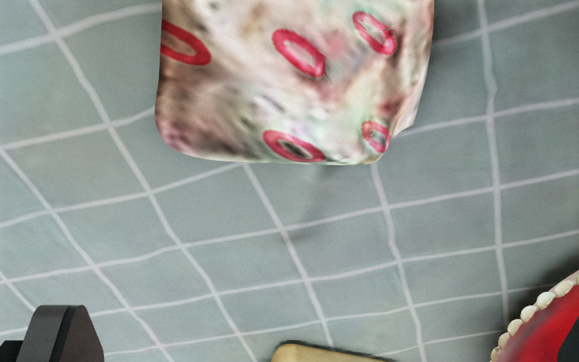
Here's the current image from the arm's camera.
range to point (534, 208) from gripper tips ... 7.2 in
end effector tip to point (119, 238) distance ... 7.4 in
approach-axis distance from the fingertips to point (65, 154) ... 4.7 in
